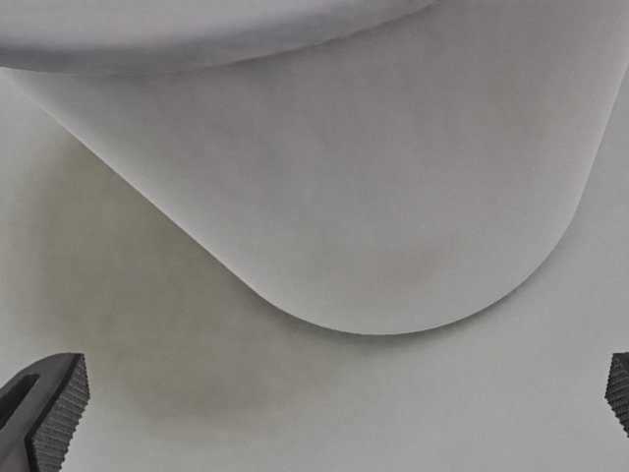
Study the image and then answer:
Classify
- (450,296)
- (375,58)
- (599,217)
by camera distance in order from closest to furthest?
(375,58), (450,296), (599,217)

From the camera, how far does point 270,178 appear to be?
17.7 cm

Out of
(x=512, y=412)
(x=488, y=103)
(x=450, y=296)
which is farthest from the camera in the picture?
(x=512, y=412)

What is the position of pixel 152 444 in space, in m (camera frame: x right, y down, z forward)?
(-0.073, 0.094, 0.339)

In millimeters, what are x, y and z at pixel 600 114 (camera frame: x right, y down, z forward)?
(87, -37, 228)

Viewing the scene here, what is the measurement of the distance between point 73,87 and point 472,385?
0.729ft

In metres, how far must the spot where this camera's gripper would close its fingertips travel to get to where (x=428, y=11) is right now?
0.065

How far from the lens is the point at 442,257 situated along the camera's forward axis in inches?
9.57

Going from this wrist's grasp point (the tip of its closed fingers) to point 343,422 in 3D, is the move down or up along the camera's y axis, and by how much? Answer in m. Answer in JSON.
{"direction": "down", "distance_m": 0.055}

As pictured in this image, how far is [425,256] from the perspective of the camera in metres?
0.238

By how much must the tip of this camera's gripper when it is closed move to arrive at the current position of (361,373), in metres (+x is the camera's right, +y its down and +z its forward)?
(0.014, 0.035, 0.197)

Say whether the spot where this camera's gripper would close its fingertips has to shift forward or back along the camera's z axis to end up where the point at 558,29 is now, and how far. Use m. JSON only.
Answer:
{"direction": "forward", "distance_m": 0.020}

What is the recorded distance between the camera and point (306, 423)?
0.327 metres

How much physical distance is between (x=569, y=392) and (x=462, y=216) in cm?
12.9

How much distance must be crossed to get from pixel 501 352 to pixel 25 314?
9.25 inches

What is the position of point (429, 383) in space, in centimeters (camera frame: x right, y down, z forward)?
(4.9, 6.3, 32.2)

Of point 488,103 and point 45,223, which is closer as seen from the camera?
point 488,103

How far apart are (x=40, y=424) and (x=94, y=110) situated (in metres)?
0.074

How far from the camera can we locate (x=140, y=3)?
0.375ft

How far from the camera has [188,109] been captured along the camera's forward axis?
149mm

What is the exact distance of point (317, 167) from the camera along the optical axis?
0.172 meters

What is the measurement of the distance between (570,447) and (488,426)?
1.27 inches

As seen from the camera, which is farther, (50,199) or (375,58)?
(50,199)

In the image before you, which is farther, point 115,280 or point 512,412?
point 115,280

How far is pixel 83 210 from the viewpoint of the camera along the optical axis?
0.400 metres

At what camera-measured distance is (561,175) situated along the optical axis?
0.238 metres

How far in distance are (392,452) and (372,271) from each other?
0.106m
